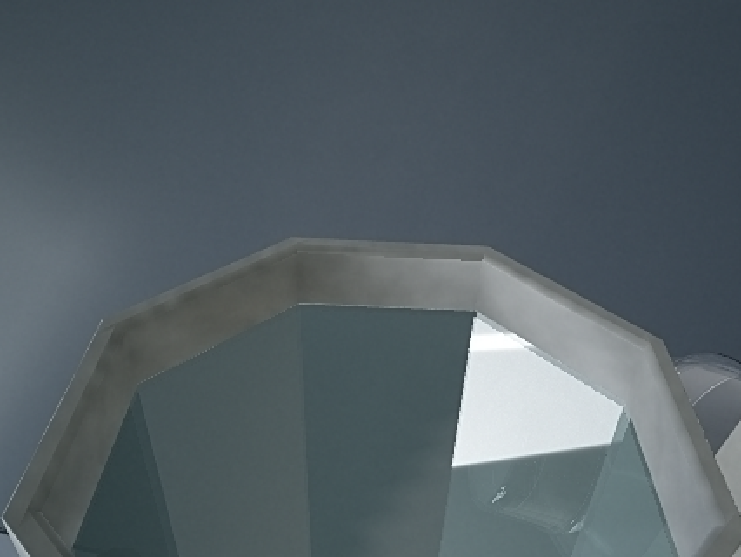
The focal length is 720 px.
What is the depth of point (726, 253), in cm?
83.3
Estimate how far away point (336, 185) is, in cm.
77.9
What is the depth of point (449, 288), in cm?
12.1
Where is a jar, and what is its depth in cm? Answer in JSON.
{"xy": [329, 549], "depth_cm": 16.7}
